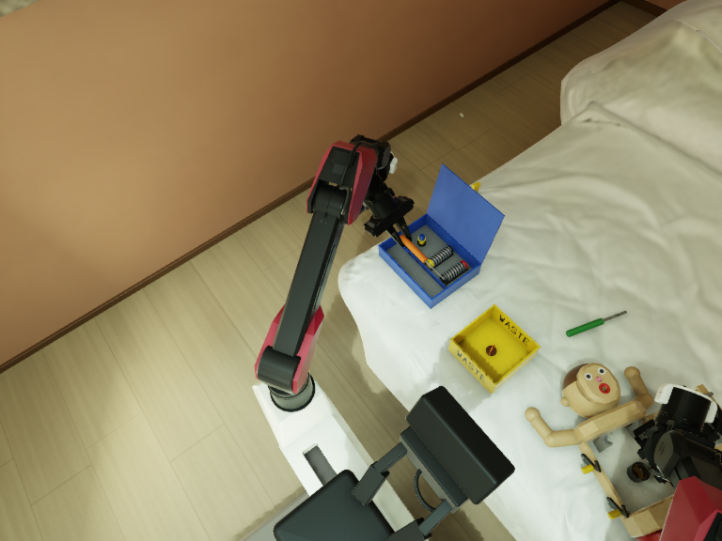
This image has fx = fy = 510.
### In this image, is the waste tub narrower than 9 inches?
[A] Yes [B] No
[A] Yes

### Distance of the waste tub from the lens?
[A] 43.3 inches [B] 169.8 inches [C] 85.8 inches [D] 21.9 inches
[A] 43.3 inches

